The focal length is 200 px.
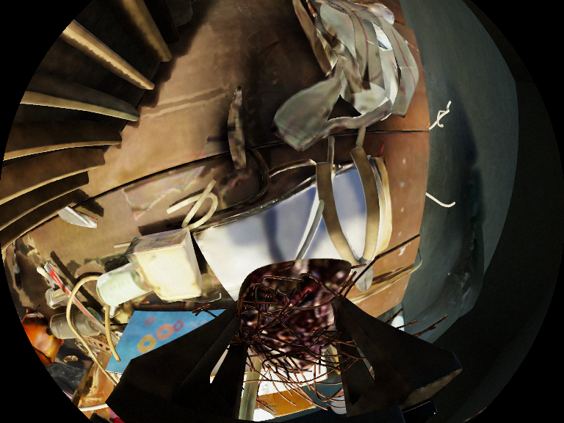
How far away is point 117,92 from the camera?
0.070 meters

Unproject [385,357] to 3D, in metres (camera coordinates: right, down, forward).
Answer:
(0.028, 0.040, 0.038)

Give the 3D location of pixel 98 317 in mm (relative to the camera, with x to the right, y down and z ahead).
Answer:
(-232, 134, 142)

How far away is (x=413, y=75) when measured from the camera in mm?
115

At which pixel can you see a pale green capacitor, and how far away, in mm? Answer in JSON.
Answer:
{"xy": [117, 287], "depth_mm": 117}

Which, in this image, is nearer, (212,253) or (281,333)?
(281,333)

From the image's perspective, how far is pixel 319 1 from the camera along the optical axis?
0.096 meters

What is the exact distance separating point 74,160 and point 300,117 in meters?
0.153

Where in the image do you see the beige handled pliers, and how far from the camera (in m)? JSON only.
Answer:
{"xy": [374, 208], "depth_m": 0.169}

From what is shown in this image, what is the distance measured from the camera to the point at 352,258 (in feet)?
0.604

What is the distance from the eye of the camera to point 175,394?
0.026 metres

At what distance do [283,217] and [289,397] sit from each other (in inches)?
9.29

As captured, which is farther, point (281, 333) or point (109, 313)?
point (109, 313)

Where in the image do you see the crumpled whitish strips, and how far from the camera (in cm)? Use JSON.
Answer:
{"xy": [358, 71], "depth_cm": 12.5}

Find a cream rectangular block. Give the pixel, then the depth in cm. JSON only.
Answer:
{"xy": [162, 272], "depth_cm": 12.5}

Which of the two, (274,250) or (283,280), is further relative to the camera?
(274,250)

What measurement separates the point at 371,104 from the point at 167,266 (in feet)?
0.691

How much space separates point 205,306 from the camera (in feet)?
0.238

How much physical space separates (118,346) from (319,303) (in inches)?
7.87

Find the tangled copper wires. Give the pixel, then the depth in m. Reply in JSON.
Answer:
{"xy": [286, 294], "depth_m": 0.073}

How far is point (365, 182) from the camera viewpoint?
16.0cm

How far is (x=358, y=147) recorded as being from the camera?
0.150m
